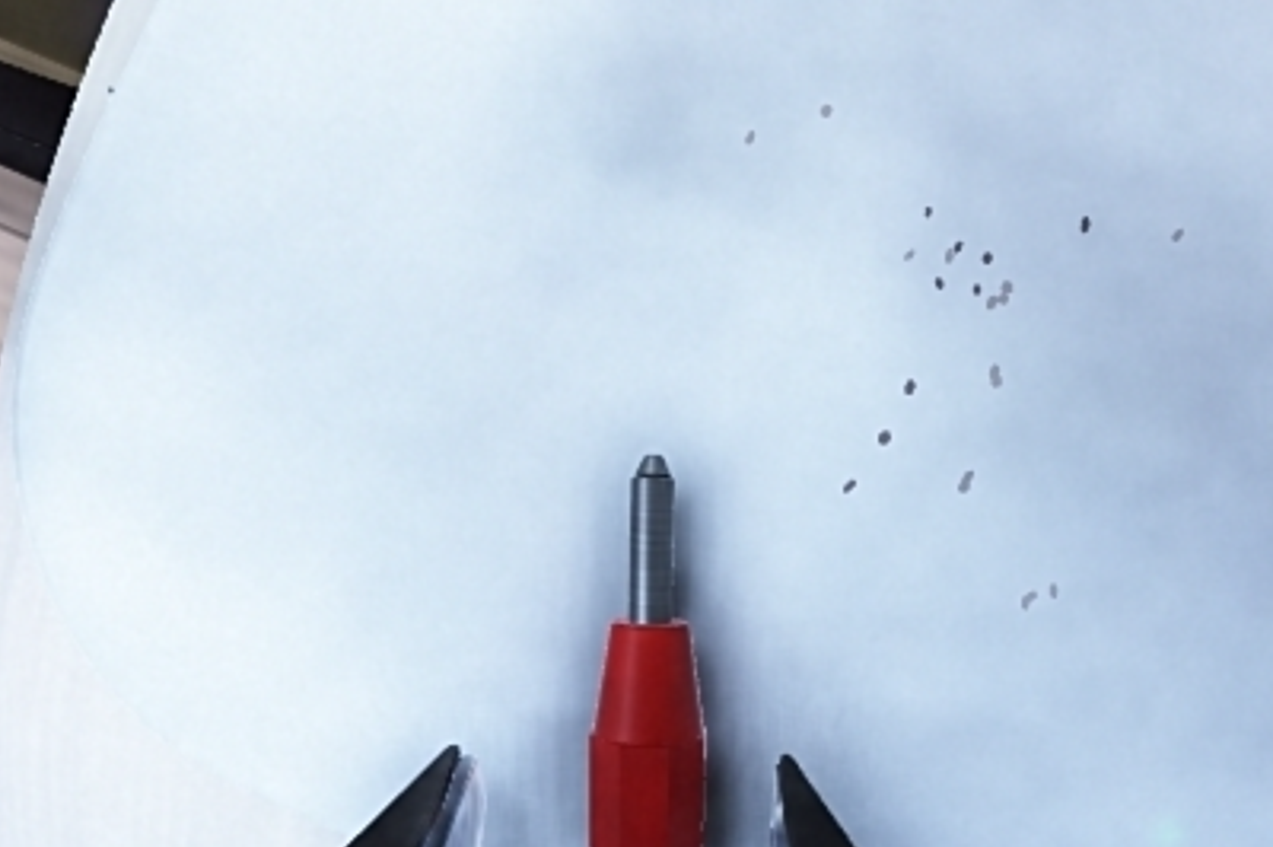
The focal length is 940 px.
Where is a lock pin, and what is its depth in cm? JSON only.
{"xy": [663, 743], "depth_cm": 9.7}
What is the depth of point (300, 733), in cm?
11.0
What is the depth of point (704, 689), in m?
0.110
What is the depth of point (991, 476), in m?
0.109
